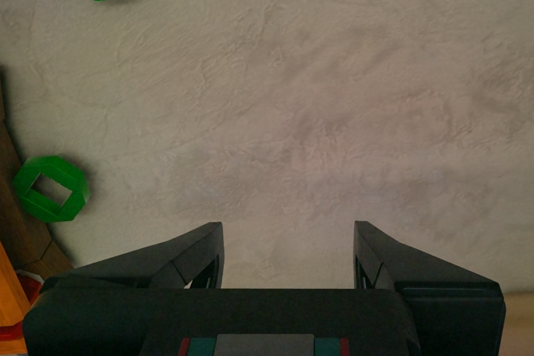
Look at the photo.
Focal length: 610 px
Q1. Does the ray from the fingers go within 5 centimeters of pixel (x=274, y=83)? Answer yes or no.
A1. Yes.

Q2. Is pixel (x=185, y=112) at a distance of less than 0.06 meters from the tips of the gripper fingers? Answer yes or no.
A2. No.

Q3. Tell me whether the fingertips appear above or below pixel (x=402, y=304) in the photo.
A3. Above.

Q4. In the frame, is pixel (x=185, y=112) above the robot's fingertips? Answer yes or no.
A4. Yes.

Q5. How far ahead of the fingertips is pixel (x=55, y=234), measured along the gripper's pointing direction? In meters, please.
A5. 0.11

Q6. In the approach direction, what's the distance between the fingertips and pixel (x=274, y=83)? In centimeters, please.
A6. 10

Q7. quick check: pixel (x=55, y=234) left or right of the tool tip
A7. left

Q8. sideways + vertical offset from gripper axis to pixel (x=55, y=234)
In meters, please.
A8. 0.13 left and 0.06 down

